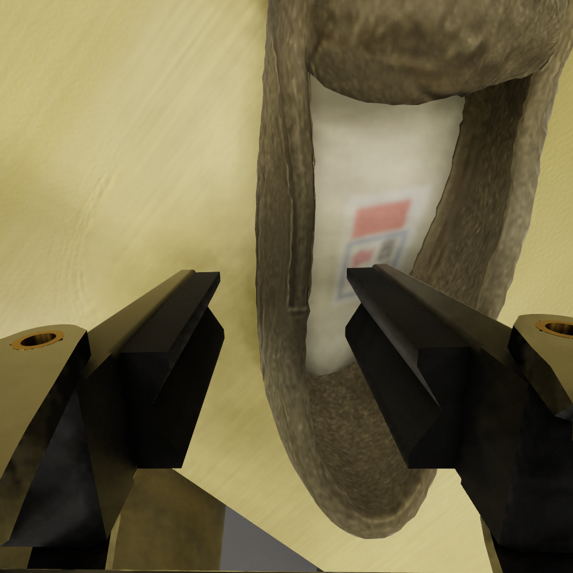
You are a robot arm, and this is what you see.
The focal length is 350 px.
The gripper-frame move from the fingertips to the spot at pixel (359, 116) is 2.6 cm to the right, 5.8 cm up and 3.4 cm forward.
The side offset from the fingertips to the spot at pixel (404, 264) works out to 4.8 cm to the right.
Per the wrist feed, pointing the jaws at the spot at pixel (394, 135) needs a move up.
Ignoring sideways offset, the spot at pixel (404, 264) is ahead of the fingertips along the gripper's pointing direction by 3.6 cm.
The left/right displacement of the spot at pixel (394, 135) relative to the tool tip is 3.9 cm to the right.
